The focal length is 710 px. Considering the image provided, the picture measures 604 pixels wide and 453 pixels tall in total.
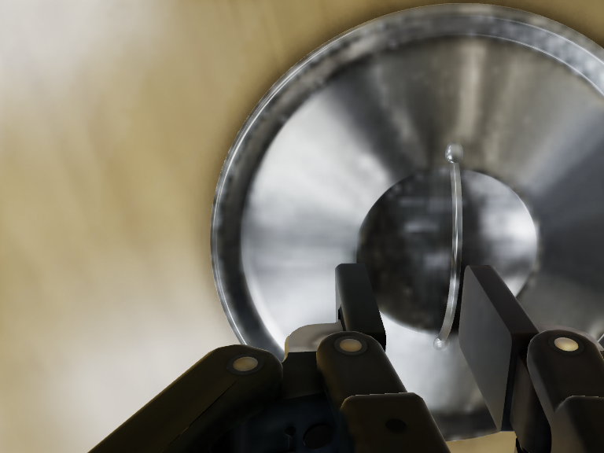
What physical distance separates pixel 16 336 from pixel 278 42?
0.109 m

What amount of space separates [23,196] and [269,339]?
0.246 ft

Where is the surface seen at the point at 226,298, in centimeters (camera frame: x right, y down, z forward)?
(-2.0, 1.9, 18.6)

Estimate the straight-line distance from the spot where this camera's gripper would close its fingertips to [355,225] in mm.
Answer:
23

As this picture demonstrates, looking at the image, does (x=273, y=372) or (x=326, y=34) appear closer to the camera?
(x=273, y=372)

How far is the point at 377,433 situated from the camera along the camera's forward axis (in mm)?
92

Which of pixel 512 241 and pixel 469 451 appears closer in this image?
pixel 512 241

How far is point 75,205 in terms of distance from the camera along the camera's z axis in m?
0.183

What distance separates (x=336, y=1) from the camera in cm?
16.6

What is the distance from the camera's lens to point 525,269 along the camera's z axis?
181 mm

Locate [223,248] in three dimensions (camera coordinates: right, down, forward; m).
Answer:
(-0.020, 0.006, 0.182)

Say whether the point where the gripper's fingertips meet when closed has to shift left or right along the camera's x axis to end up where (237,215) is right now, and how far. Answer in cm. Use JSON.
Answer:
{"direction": "left", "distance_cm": 4.3}

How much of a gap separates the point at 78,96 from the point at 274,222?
58mm

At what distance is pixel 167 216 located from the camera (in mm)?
185

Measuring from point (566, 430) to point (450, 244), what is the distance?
3.34 inches

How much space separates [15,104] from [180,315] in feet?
0.227

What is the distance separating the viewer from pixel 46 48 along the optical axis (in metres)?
0.169

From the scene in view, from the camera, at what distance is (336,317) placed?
0.163 meters

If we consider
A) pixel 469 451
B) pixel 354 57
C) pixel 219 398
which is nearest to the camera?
pixel 219 398

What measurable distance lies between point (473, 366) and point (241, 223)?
0.067m

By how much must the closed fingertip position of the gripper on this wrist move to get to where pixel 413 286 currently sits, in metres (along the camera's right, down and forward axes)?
(0.003, -0.002, 0.015)

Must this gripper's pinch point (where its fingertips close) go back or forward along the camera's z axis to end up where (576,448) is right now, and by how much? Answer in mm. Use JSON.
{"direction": "back", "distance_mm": 74}

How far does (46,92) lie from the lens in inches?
6.81

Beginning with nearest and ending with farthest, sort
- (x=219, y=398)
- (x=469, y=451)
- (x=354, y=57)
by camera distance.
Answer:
(x=219, y=398), (x=354, y=57), (x=469, y=451)

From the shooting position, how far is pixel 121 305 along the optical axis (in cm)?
19.4

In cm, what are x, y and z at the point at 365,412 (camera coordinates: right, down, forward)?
(0.9, 2.5, 9.7)

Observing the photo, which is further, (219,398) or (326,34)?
(326,34)
